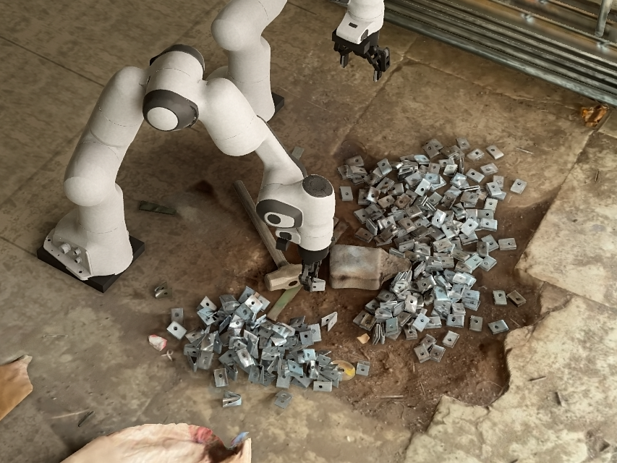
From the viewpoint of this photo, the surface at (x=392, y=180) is 4.26 m away.
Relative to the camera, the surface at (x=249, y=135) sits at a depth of 3.59 m.
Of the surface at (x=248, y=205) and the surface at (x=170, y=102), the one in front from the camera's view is the surface at (x=170, y=102).
